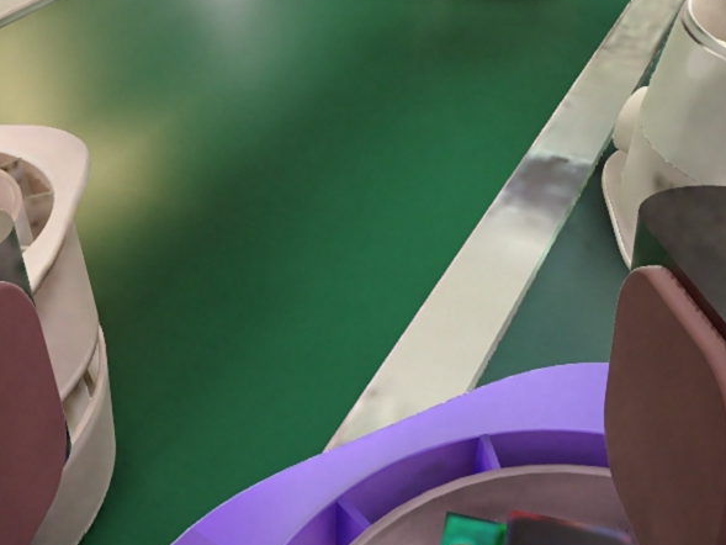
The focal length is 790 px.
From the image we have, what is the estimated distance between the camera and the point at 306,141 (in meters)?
0.449

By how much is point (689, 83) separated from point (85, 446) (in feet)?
0.829

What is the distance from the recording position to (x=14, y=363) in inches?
3.41

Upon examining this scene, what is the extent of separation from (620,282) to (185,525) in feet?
0.662

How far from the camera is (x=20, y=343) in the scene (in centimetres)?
8.8

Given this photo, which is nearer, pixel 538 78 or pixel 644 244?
pixel 644 244

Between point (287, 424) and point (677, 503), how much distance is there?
0.765ft

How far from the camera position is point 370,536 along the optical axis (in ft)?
0.469

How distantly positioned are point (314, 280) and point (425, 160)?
112 mm

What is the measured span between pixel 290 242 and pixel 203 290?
1.95 inches

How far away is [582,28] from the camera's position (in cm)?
55.3

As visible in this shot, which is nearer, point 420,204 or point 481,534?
point 481,534

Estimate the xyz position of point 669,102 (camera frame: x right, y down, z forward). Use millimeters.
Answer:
(123, -68, 313)

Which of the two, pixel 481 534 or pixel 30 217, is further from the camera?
pixel 30 217

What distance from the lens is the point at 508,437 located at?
0.531ft

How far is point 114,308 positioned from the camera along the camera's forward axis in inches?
13.71

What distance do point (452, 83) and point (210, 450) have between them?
0.300 meters

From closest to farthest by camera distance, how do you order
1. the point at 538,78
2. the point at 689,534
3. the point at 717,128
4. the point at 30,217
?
the point at 689,534, the point at 30,217, the point at 717,128, the point at 538,78

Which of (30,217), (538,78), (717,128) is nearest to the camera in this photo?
(30,217)

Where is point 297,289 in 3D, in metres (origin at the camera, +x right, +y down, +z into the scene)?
(-0.029, 0.007, 0.355)

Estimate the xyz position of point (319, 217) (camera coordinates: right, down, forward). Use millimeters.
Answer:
(-22, -28, 394)

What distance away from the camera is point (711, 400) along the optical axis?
0.216ft

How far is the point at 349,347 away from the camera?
327mm
